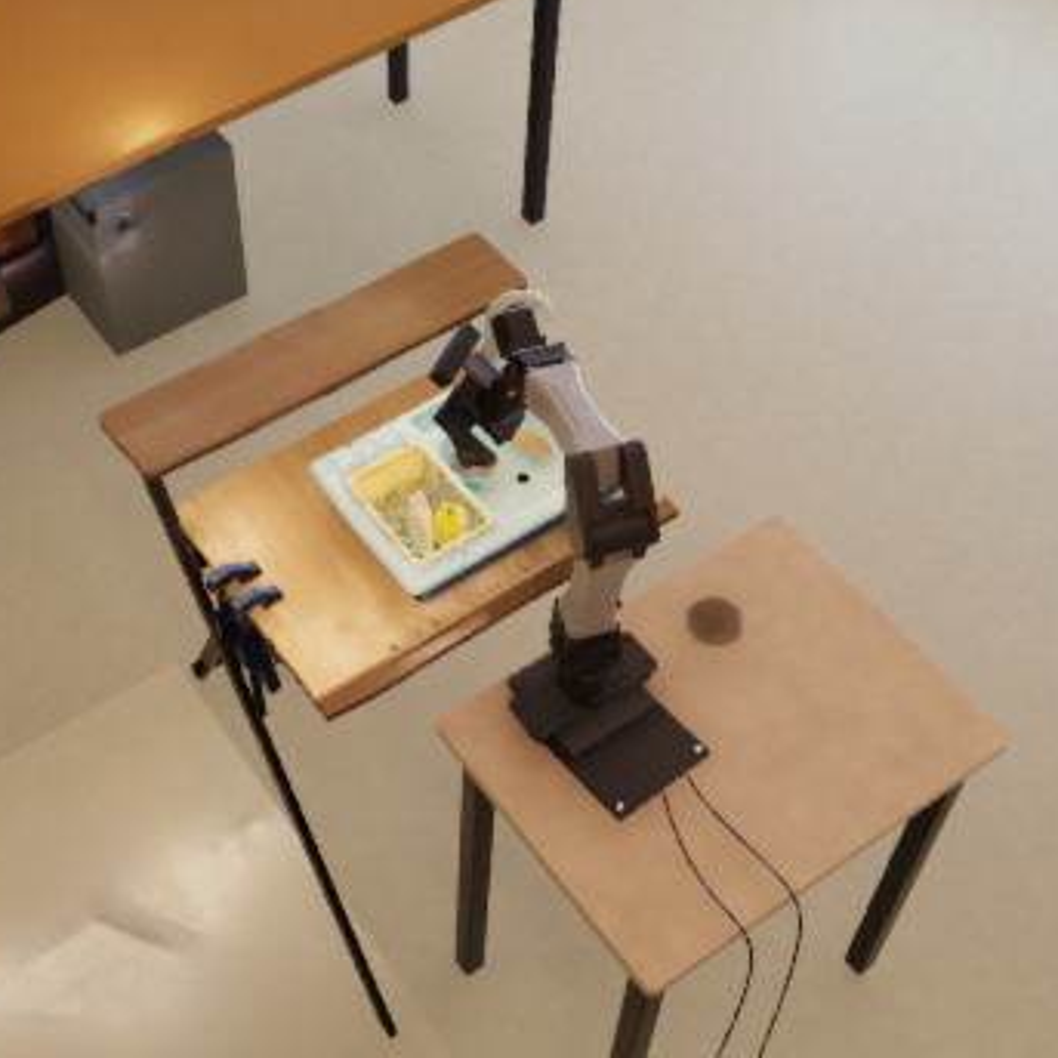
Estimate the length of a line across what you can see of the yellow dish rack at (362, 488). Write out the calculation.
True span ≈ 12.2 cm
Opposite edges: (382, 531), (450, 474)
Span in the image = √((450 - 382)² + (531 - 474)²) = 89 px
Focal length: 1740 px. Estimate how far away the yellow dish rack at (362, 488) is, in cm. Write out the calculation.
Distance = focal length · true span / span in the image = 1740 · 12.2 / 89 = 238.5 cm
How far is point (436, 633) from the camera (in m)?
2.351
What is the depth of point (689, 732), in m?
2.248
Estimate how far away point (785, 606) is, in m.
2.377
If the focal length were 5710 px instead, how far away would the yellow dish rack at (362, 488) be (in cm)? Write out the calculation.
Distance = focal length · true span / span in the image = 5710 · 12.2 / 89 = 782.7 cm
